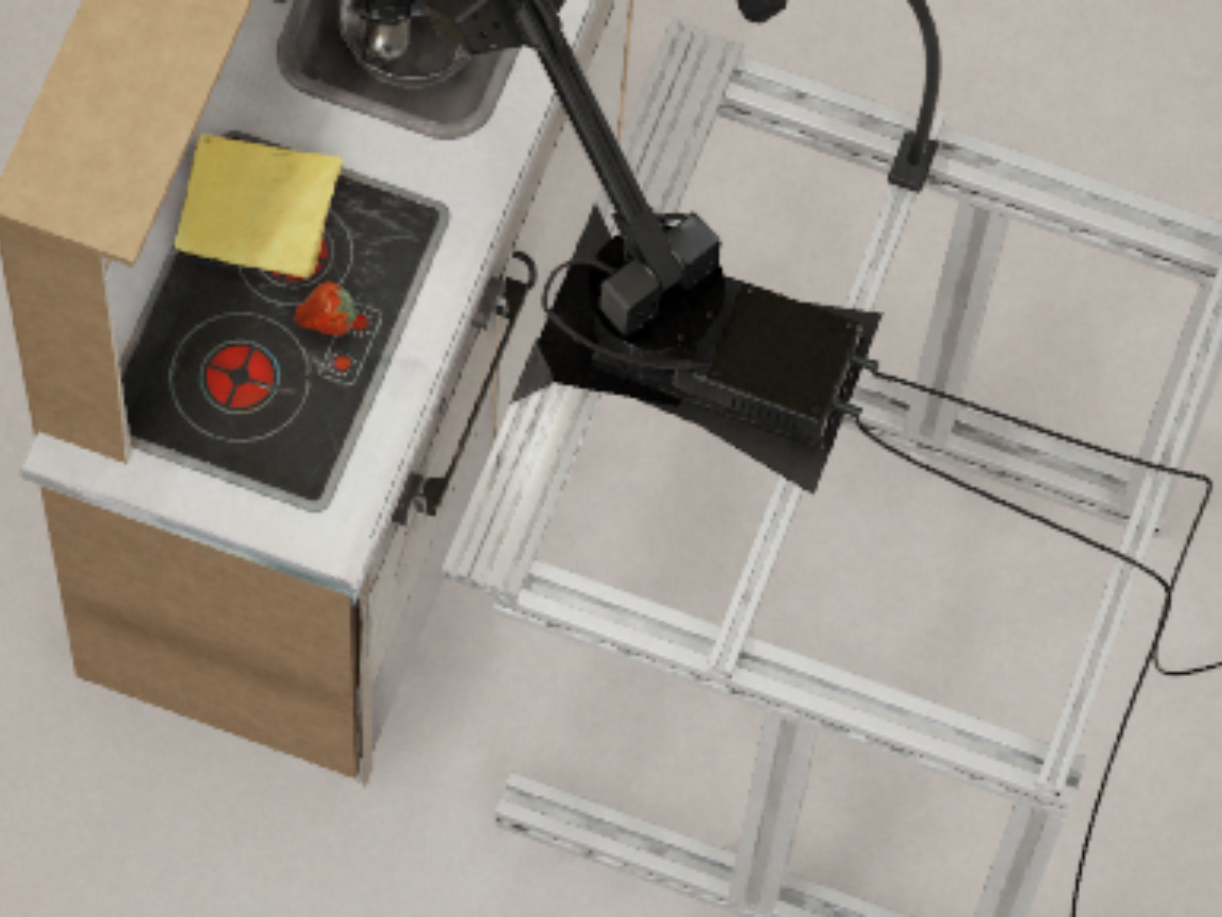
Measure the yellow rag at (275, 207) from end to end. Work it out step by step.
Physical size ≈ 10.8 cm
Edge pixels: (188, 189), (323, 218)
Size in pixels = sqrt((323 - 188)^2 + (218 - 189)^2) = 138 px
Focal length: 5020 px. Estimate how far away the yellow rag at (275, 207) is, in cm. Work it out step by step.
Depth = focal length * physical size / size in pixels = 5020 * 10.8 / 138 = 392.9 cm
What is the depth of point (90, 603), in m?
4.133
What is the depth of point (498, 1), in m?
3.581
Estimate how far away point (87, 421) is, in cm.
378.7
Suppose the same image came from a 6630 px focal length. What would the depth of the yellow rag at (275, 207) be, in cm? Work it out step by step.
Depth = focal length * physical size / size in pixels = 6630 * 10.8 / 138 = 518.9 cm
